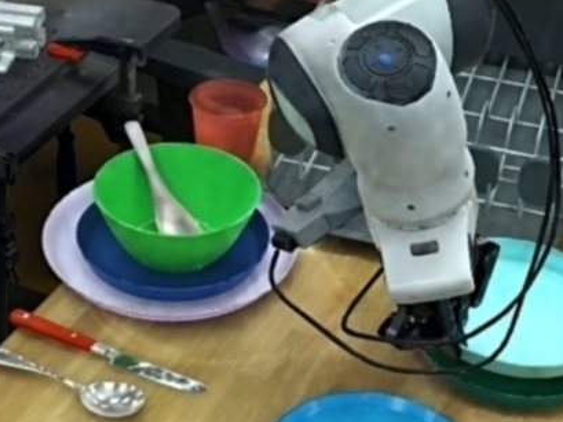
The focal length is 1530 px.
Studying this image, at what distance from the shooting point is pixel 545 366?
1293 millimetres

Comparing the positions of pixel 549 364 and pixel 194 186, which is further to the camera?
pixel 194 186

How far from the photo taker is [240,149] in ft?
5.159

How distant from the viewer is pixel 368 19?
3.714ft

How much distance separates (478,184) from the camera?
56.64 inches

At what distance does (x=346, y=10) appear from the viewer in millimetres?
1142

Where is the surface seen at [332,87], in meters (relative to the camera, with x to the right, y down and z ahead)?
(0.036, -0.087, 1.079)

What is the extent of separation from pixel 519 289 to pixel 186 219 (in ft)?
1.056

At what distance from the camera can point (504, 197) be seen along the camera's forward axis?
1548mm

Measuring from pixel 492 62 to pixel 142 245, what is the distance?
546 millimetres

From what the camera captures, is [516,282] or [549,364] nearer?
[549,364]

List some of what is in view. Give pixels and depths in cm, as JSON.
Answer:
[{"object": "butter knife", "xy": [156, 371], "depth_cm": 133.2}, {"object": "silver spoon", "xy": [102, 404], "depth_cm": 129.6}]

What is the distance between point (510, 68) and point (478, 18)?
61.0 centimetres

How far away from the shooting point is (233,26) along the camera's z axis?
221.8cm

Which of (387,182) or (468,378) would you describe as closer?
(387,182)

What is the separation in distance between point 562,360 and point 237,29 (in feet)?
3.311

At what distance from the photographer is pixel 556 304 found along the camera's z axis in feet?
4.588

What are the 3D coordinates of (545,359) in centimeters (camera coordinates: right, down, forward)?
(22.9, 12.9, 133.2)
